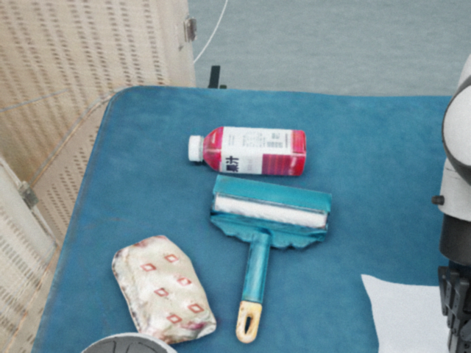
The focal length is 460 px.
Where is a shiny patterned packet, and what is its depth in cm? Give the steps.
Position in the image: (168, 284)
Endpoints: (141, 240), (183, 341)
Span in pixels = sqrt((183 - 141)^2 + (341 - 240)^2) = 109 px
Real span: about 14.4 cm
Depth = focal length * real span / span in pixels = 460 * 14.4 / 109 = 60.8 cm
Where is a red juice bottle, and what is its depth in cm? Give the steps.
Position in the image: (244, 156)
Endpoints: (198, 148), (306, 153)
Span in pixels = sqrt((306 - 198)^2 + (153 - 148)^2) = 108 px
Real span: about 16.6 cm
Depth = focal length * real span / span in pixels = 460 * 16.6 / 108 = 70.7 cm
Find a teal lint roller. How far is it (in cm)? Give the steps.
Position in the image: (238, 209)
Endpoints: (247, 343), (274, 184)
Span in pixels = sqrt((274 - 247)^2 + (343 - 184)^2) = 161 px
Real span: about 21.7 cm
Depth = focal length * real span / span in pixels = 460 * 21.7 / 161 = 62.0 cm
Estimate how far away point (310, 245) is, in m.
0.665
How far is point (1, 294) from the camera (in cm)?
62.2
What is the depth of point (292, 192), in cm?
65.4
